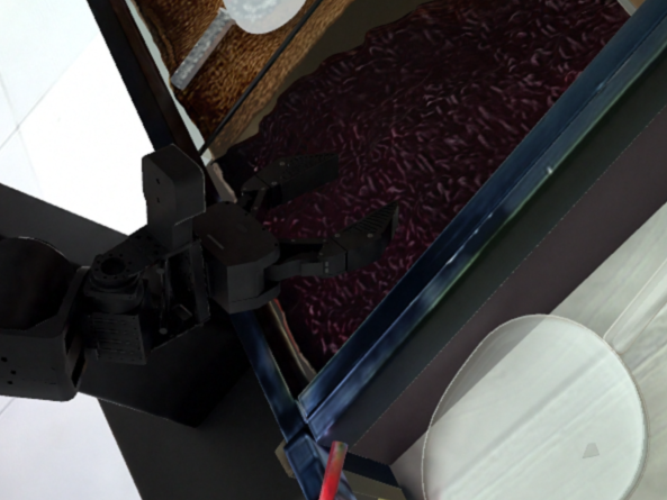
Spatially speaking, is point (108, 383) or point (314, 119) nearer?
point (314, 119)

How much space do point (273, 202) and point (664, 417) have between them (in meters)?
0.386

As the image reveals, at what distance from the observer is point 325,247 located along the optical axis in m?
1.315

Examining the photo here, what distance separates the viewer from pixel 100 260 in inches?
49.37

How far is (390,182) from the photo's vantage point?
154.0cm

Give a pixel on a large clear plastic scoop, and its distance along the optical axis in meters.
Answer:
(485, 447), 1.366 meters

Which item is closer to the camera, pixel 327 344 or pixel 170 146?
pixel 170 146

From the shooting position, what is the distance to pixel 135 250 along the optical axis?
126.1cm

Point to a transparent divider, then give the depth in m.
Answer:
[348, 12], 1.634 m

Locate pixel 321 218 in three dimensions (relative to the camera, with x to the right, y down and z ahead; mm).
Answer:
(-12, -32, 1569)

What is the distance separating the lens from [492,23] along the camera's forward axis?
1622mm

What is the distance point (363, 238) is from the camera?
132.3cm

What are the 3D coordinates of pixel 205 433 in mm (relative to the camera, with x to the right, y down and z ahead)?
(-181, 258, 2203)

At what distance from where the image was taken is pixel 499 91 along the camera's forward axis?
1.552 metres

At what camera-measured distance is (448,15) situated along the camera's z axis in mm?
1641

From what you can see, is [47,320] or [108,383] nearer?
[47,320]

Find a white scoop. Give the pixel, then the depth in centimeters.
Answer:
(248,1), 170.3 centimeters

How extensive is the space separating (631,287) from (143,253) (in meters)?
0.412

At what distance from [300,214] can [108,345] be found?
354mm

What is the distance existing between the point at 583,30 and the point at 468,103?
13.6 cm
